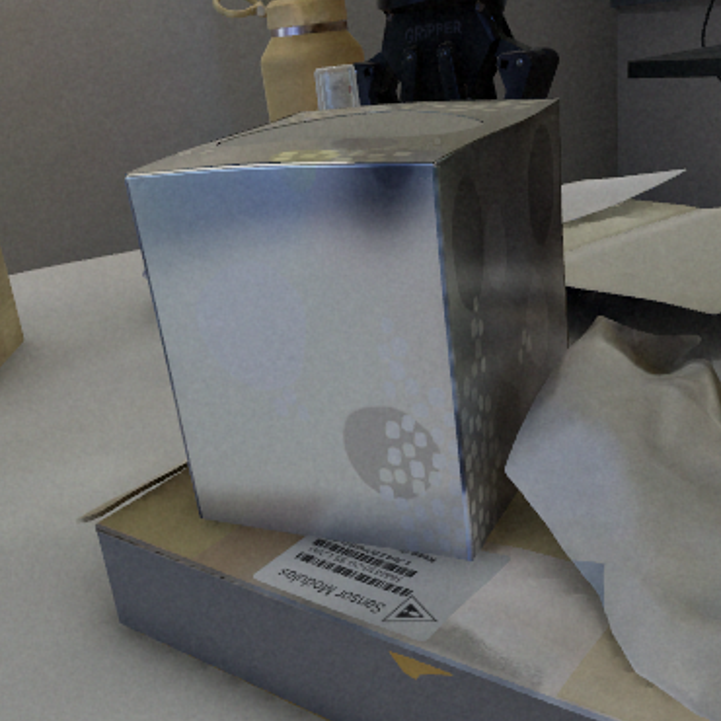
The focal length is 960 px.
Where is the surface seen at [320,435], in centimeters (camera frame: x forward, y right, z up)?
(31.4, -1.3, -2.5)

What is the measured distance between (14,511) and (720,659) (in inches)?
14.57

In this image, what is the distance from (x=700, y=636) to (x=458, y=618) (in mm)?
68

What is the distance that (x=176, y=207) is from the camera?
305 millimetres

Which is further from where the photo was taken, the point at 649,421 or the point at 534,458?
the point at 649,421

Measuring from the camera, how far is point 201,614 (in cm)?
33.8

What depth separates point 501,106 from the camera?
0.34 metres

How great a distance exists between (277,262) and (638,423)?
0.13m

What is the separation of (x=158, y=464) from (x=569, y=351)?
0.27 metres

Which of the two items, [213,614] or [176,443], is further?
[176,443]

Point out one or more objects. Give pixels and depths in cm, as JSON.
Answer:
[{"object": "cream open book", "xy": [712, 244], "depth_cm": 67.6}, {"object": "grey box", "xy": [363, 318], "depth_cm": 28.8}]

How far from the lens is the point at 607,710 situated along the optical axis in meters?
0.24

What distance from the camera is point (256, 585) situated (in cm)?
31.1

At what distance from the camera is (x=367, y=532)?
1.055 ft

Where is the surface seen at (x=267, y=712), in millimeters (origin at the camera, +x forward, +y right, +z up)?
(320, -32, -121)

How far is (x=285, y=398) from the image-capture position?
315 mm

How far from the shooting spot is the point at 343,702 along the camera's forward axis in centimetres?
30.1
